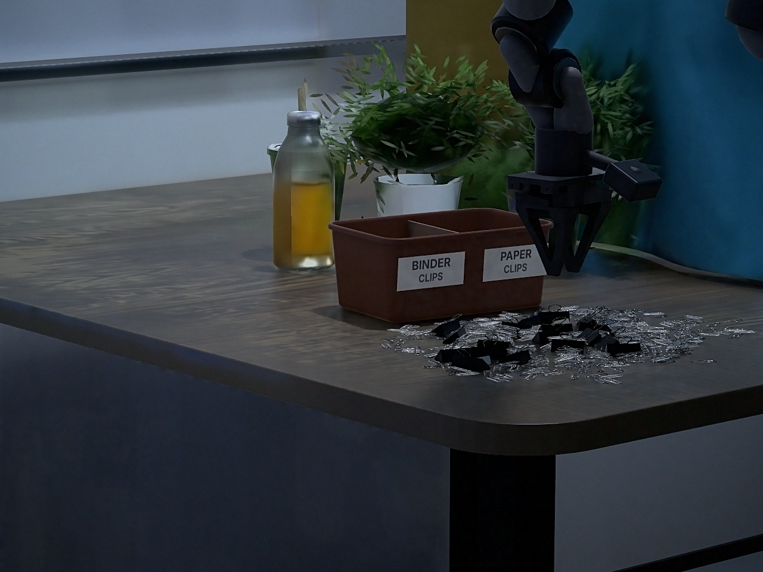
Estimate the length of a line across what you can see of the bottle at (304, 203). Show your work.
Actual span ≈ 14.6 cm
Edge pixels: (304, 140), (304, 271)
Span in the image = 271 - 140 = 131 px
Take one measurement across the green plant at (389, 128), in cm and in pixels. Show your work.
Actual span ≈ 21.5 cm
Edge pixels: (318, 128), (508, 128)
Span in the image = 508 - 318 = 190 px
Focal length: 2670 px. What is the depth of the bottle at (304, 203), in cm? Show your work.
Distance from the camera = focal length * actual span / span in the image = 2670 * 14.6 / 131 = 297.6 cm
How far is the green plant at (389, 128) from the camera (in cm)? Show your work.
Distance from the camera = focal length * actual span / span in the image = 2670 * 21.5 / 190 = 302.1 cm
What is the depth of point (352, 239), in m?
2.73
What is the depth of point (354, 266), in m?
2.73
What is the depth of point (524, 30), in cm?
255.1
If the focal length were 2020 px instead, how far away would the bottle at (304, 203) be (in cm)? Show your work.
Distance from the camera = focal length * actual span / span in the image = 2020 * 14.6 / 131 = 225.1 cm
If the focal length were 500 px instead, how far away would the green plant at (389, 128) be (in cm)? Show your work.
Distance from the camera = focal length * actual span / span in the image = 500 * 21.5 / 190 = 56.6 cm
